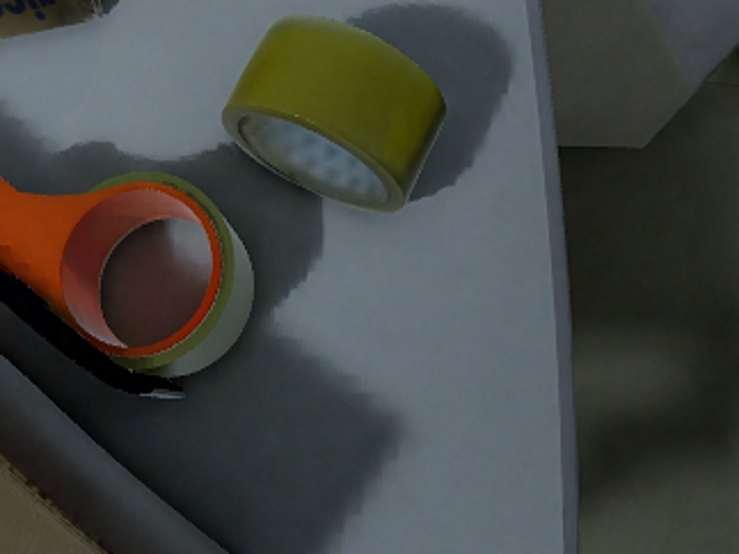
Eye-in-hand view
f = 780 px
In this photo, of the spot at pixel (56, 509) and the spot at pixel (94, 92), the one closer to the camera is the spot at pixel (56, 509).
The z-distance from the camera to the spot at pixel (538, 355) is 39 centimetres.
From the look of it, the spot at pixel (28, 548) is 25 centimetres from the camera.
In this image, the depth of the spot at pixel (362, 429) is roughly 38 centimetres.
